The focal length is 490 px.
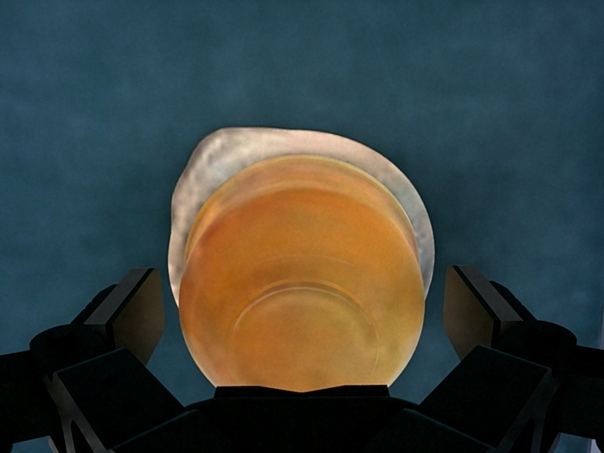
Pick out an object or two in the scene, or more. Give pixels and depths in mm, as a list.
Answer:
- orange jelly cup (262, 293): 115 mm

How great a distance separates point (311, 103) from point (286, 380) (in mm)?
82

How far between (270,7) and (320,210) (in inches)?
2.56

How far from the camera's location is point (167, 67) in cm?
14.9

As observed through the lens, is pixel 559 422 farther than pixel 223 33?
No

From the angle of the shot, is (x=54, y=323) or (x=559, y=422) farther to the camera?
(x=54, y=323)

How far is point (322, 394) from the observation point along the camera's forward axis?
0.087 metres

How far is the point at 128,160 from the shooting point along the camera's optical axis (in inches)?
6.22

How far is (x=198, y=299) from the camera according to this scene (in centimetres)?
12.5

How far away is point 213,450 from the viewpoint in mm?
62

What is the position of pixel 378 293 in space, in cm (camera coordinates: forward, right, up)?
(11.9, 1.8, -1.6)

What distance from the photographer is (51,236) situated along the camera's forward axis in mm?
166

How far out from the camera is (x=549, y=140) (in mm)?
156

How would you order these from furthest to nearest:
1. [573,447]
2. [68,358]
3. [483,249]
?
[573,447] > [483,249] > [68,358]

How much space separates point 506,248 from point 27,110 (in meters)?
0.161

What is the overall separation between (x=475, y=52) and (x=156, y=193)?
0.109 m

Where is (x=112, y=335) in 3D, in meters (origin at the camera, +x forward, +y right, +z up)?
(0.112, -0.043, -0.025)

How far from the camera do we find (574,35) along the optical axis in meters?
0.147
